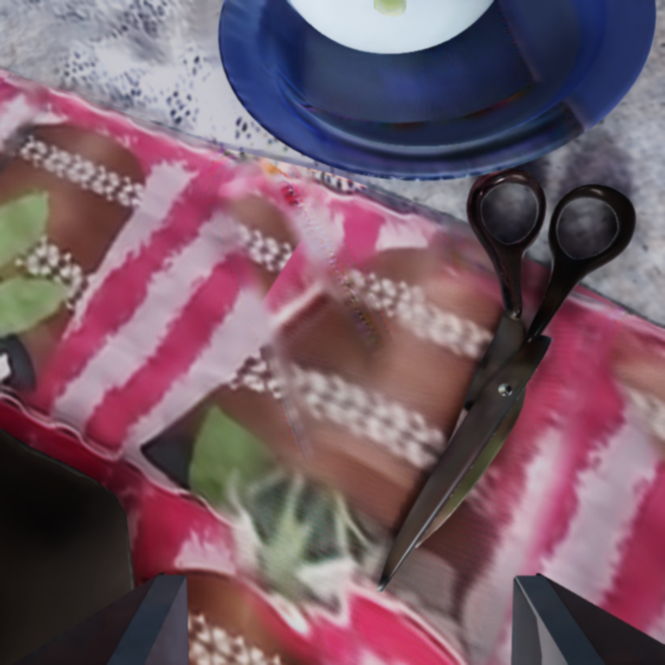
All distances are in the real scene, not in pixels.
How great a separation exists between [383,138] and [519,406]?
0.456 ft

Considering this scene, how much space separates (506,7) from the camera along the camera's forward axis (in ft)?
1.122

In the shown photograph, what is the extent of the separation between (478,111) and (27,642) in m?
0.281

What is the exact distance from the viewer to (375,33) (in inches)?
11.83

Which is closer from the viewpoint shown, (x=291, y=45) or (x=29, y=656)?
(x=29, y=656)

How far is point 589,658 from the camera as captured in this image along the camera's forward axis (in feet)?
0.369

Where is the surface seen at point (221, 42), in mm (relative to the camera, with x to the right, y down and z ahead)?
(-53, -137, 324)

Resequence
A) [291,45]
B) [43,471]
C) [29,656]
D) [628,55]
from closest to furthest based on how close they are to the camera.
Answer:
1. [29,656]
2. [43,471]
3. [628,55]
4. [291,45]

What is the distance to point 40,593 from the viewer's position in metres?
0.238

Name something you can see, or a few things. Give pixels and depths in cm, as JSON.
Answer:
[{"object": "black handled scissors", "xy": [503, 389], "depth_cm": 25.7}]

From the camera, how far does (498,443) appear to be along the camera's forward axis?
0.826 ft

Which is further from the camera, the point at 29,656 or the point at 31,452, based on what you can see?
the point at 31,452

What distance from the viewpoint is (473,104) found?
31.8cm

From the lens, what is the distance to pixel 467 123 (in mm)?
314

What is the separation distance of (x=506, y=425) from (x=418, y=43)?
0.578 feet

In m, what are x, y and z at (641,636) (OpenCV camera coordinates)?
(0.054, 0.053, 0.120)

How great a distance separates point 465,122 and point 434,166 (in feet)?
0.155

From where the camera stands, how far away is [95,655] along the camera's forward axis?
11.4 cm
